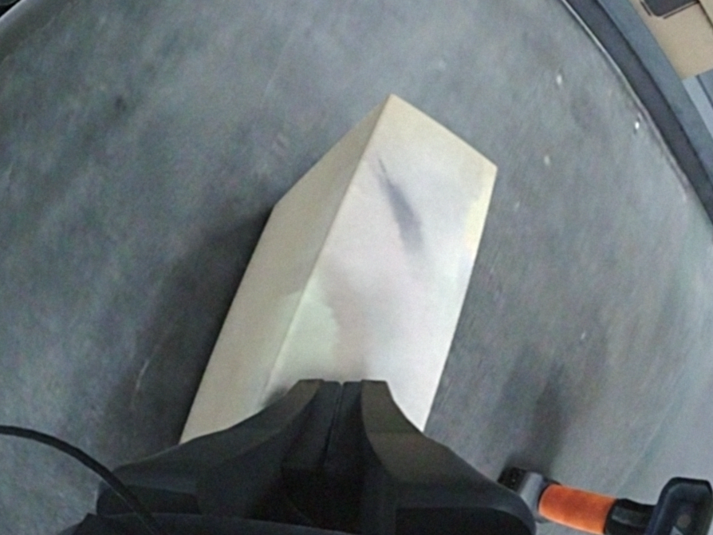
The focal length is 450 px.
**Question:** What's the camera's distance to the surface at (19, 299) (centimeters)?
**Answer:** 20.2

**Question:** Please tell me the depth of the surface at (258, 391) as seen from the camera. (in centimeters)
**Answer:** 12.1

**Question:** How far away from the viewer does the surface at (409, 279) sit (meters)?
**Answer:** 0.139

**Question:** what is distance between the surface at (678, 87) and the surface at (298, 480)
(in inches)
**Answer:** 28.2

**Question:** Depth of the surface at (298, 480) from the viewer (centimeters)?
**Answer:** 7.3

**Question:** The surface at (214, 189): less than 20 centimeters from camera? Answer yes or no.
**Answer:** no

